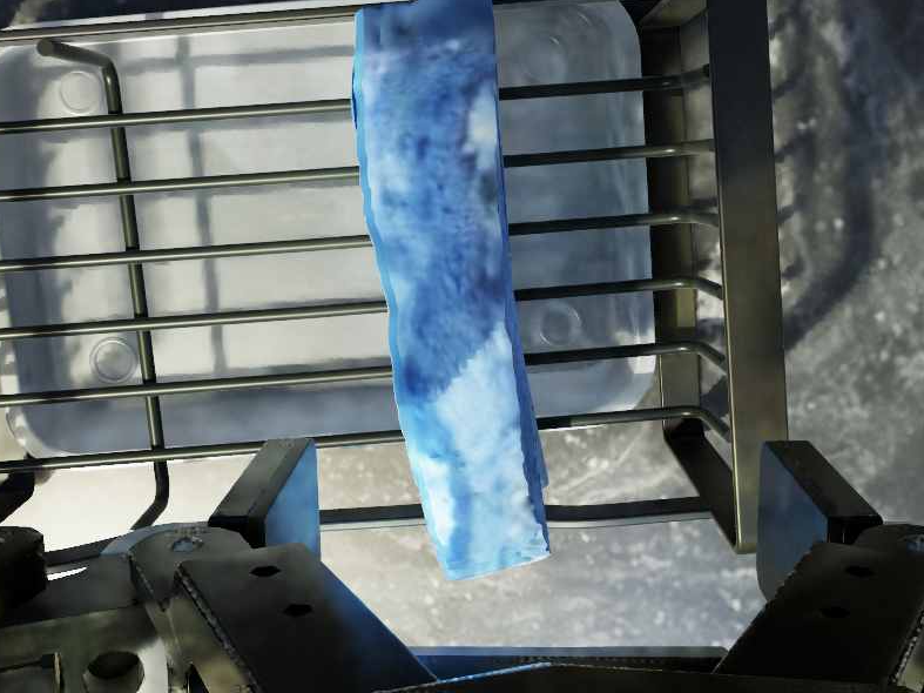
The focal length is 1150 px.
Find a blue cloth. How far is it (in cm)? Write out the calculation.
Location: (485, 406)
Opposite edges: (415, 0), (483, 576)
Span in the image = √((483 − 415)² + (576 − 0)²) = 580 px
Physical span ≈ 10.3 cm
Distance = focal length × physical span / span in the image = 1150 × 10.3 / 580 = 20.4 cm
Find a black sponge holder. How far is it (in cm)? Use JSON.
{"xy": [750, 162], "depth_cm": 20.5}
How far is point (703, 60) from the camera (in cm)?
29.3
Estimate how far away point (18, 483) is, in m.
0.299
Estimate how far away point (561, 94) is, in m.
0.260
